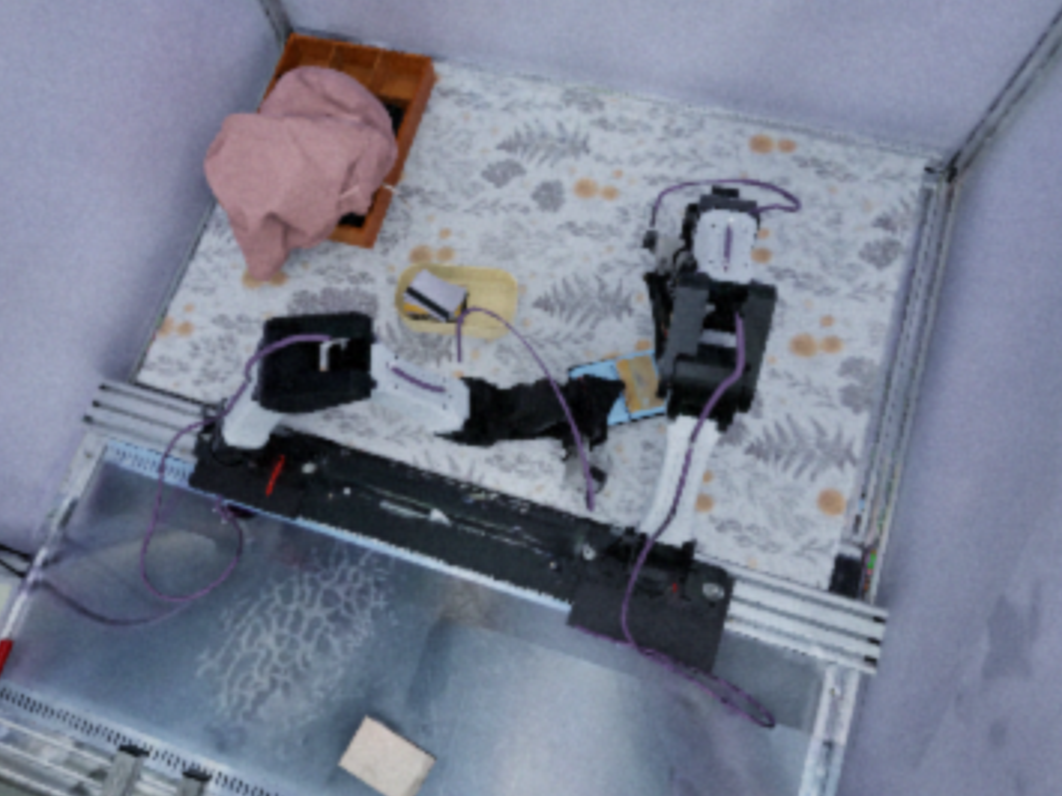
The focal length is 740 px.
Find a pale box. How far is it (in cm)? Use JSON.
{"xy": [369, 752], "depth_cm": 99.6}
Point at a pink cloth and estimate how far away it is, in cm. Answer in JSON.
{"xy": [279, 151], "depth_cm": 103.2}
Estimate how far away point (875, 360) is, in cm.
109.0
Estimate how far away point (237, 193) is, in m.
1.049
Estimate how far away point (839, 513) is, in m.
1.039
